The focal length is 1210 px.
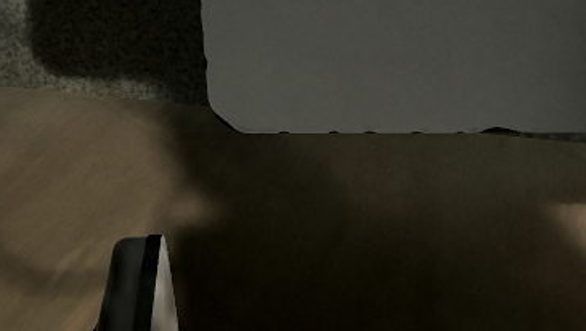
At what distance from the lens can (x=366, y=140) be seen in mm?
1300

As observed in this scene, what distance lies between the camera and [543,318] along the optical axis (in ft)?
2.950

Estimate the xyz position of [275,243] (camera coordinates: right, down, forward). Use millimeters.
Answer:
(-15, 65, 1009)

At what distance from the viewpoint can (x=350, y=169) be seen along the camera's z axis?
3.951 ft

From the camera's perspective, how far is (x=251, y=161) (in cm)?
121.0

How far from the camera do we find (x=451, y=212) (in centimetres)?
110.3

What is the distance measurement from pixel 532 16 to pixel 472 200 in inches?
31.64

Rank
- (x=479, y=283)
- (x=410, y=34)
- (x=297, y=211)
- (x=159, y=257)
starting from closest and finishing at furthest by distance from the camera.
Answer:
(x=159, y=257) → (x=410, y=34) → (x=479, y=283) → (x=297, y=211)

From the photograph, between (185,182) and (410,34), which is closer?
(410,34)

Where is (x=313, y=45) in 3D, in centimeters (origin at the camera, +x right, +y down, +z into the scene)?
(0.6, -3.5, 35.8)

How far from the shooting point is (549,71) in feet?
1.151

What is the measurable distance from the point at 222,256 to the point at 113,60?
1.583 ft

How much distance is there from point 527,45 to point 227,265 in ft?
2.073

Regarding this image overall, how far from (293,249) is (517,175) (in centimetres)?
31.9

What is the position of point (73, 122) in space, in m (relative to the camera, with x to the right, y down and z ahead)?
(-0.237, -0.046, 1.300)

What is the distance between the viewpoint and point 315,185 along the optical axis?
1.152 metres

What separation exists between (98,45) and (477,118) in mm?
1074

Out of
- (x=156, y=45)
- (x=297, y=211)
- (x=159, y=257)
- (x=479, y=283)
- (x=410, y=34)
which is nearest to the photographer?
(x=159, y=257)

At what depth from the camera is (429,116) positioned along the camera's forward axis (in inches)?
14.21

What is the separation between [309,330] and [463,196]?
336 mm

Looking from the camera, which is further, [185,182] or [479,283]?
[185,182]

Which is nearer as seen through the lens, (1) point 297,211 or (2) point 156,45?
(1) point 297,211

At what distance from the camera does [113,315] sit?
0.131 m
